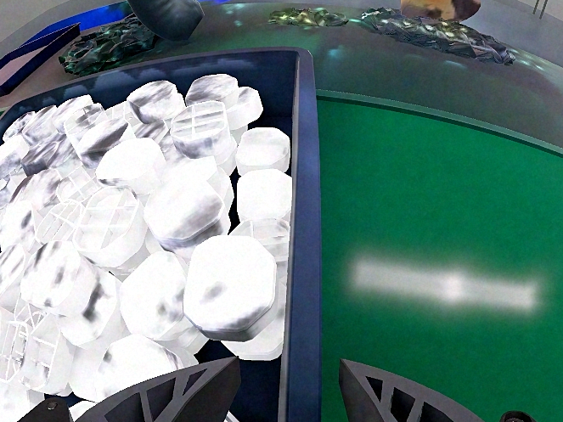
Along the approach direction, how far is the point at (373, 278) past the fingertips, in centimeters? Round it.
9
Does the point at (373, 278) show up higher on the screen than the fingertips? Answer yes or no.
yes
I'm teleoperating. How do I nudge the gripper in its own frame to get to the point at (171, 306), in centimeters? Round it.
left: 6, up: 2, forward: 3
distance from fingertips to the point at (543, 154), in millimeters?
361
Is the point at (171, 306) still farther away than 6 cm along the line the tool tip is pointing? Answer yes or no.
no
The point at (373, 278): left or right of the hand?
right
